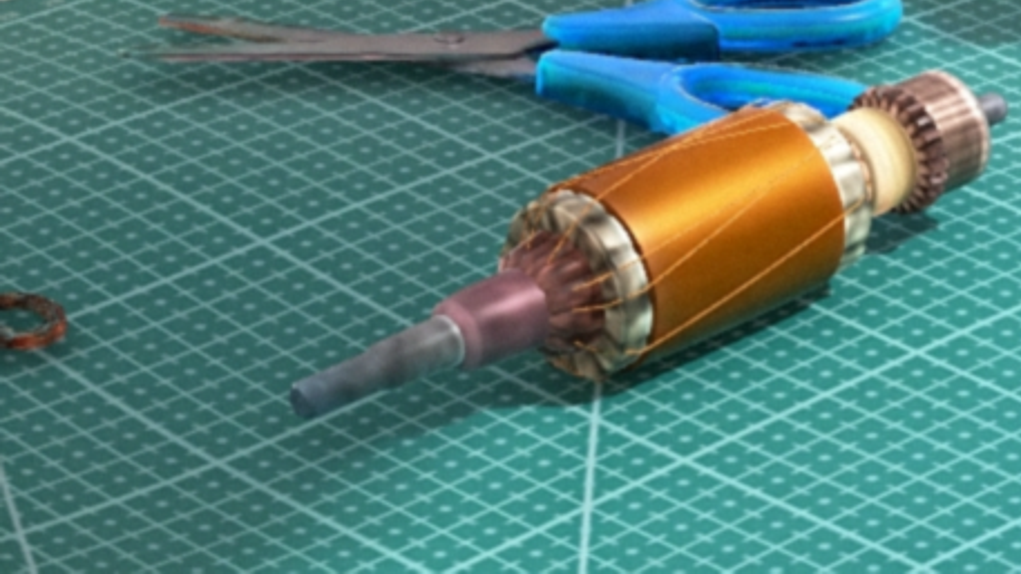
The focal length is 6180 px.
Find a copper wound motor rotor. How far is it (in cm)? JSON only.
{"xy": [669, 211], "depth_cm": 98.8}
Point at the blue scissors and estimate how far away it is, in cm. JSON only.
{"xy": [626, 56], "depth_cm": 111.0}
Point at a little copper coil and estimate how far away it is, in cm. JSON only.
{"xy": [5, 302], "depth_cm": 100.9}
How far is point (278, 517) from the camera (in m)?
0.956
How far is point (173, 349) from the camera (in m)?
1.004
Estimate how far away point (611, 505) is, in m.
0.958
